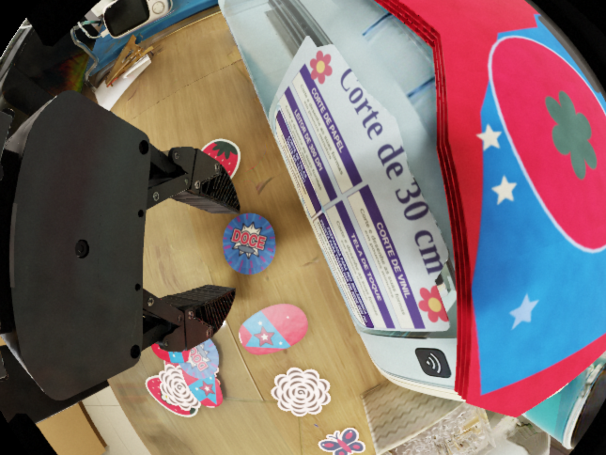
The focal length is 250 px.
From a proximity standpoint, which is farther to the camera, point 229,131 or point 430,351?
point 229,131

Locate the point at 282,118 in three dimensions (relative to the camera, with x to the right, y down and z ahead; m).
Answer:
(-0.016, -0.078, 0.169)

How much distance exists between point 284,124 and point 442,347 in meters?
0.17

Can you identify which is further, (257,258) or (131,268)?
(257,258)

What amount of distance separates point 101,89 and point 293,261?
0.43 meters

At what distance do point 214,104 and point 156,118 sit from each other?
84 millimetres

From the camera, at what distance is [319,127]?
0.13 meters

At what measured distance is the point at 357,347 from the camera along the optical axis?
208mm

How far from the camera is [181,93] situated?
0.860ft

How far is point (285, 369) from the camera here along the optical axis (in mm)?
210

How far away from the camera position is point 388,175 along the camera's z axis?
0.10 metres

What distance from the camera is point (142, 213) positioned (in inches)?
2.91

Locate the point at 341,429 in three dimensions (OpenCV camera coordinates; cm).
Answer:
(3.6, 20.6, 19.6)

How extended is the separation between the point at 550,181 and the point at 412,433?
0.17 meters

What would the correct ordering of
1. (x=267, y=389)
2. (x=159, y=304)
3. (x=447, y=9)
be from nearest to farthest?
(x=447, y=9), (x=159, y=304), (x=267, y=389)

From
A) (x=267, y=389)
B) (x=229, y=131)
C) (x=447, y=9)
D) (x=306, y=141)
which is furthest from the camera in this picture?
(x=229, y=131)

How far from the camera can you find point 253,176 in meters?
0.24

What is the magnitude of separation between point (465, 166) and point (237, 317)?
22.0cm

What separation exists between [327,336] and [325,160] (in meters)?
0.15

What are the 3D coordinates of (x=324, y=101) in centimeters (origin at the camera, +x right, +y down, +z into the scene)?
(1.1, -6.9, 12.4)

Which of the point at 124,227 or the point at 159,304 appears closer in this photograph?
the point at 124,227

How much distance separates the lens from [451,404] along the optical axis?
118 millimetres

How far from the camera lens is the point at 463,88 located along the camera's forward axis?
5.7cm
